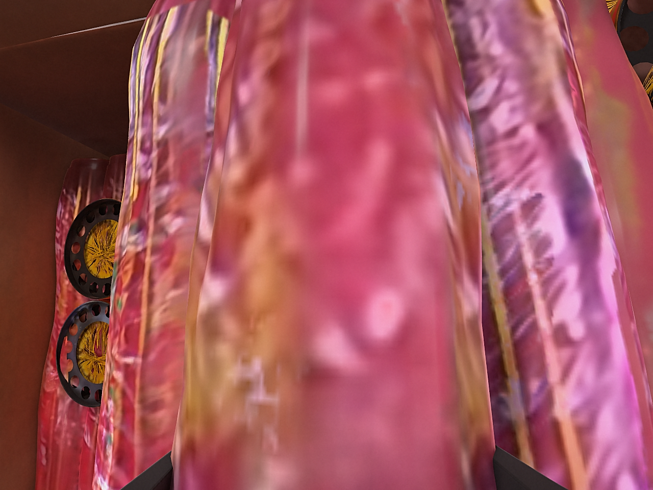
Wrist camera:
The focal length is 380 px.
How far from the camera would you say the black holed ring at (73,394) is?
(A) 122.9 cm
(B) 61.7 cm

(B) 61.7 cm

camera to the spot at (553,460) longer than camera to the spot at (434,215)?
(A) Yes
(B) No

(A) Yes

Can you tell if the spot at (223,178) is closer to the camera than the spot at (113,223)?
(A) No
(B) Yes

(B) Yes

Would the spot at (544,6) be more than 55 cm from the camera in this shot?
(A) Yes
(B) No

(B) No

